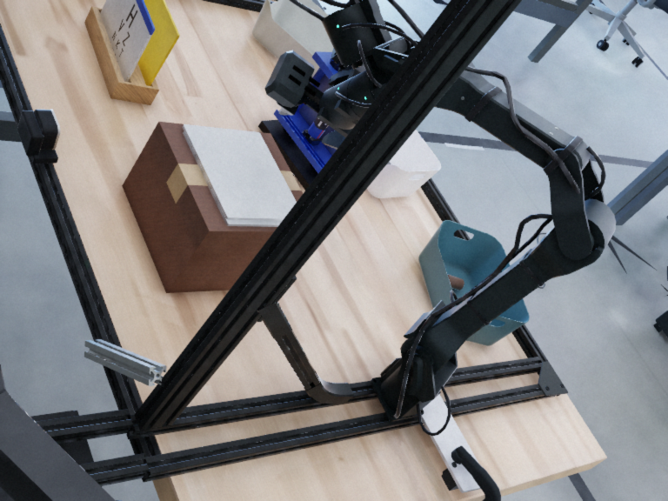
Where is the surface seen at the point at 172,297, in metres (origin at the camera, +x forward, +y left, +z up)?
(1.094, 0.208, -0.060)

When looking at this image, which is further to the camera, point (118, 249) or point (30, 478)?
point (118, 249)

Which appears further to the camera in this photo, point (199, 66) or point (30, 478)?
point (199, 66)

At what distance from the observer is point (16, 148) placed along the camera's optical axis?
235.6 cm

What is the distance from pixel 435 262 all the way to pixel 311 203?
72.1 centimetres

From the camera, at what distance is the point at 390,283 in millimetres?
1370

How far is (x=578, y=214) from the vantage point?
35.30 inches

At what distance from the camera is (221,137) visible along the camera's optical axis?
1.139 meters

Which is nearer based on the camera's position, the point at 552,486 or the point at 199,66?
the point at 199,66

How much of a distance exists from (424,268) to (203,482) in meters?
0.611

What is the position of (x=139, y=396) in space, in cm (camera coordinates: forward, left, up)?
(97.0, 22.2, -16.6)

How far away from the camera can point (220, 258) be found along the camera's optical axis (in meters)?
1.081

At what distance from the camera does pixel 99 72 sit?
131.1cm

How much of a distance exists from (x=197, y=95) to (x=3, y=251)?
0.946m

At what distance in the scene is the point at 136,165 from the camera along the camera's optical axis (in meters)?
1.146

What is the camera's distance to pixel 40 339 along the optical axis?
200.0 cm

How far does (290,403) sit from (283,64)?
417 mm
